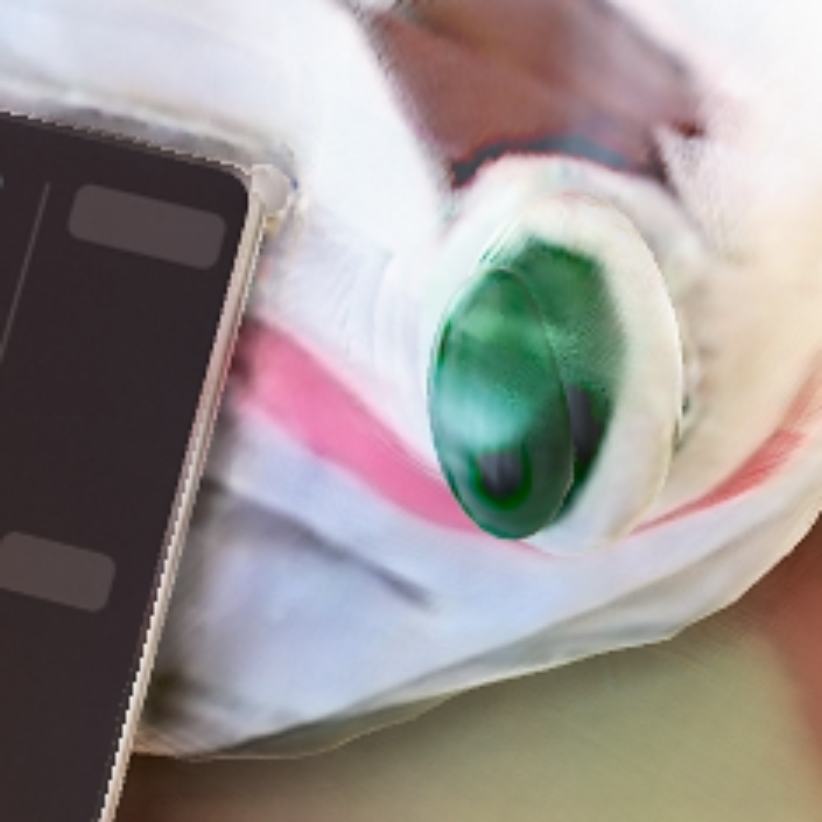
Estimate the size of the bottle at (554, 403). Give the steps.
Physical size ≈ 6.9 cm
Edges: (554, 192), (554, 555)
Apparent size = 555 − 192 = 363 px
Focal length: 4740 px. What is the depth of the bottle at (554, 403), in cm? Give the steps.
Depth = focal length × physical size ÷ apparent size = 4740 × 6.9 ÷ 363 = 90.1 cm
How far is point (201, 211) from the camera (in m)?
1.014
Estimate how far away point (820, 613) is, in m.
1.074
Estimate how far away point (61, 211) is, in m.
1.018
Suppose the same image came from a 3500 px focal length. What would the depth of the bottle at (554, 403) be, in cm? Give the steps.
Depth = focal length × physical size ÷ apparent size = 3500 × 6.9 ÷ 363 = 66.5 cm
